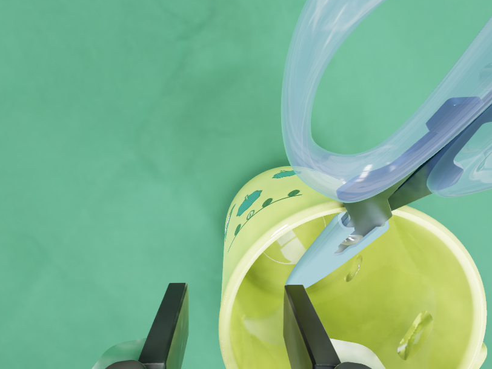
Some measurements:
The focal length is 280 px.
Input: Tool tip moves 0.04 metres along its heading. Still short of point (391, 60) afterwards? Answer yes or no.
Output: Yes
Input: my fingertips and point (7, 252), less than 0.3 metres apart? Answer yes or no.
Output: Yes
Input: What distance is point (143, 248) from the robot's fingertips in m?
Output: 0.099 metres
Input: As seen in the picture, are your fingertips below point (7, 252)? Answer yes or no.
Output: Yes
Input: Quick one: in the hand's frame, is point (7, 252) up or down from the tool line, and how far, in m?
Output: Down: 0.013 metres
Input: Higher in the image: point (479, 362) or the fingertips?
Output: The fingertips
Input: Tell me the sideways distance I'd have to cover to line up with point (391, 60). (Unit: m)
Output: Right: 0.094 metres
